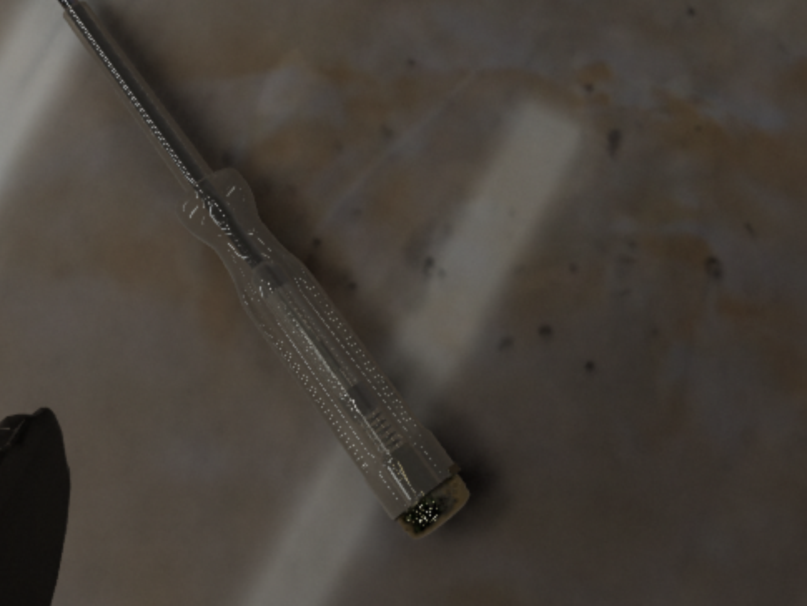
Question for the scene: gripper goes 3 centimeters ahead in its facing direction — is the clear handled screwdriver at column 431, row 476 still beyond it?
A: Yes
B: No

A

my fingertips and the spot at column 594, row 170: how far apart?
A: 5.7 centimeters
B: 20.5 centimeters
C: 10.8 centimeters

C

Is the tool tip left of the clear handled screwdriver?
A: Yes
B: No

B

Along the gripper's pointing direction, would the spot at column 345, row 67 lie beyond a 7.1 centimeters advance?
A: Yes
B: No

A

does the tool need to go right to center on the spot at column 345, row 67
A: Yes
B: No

B

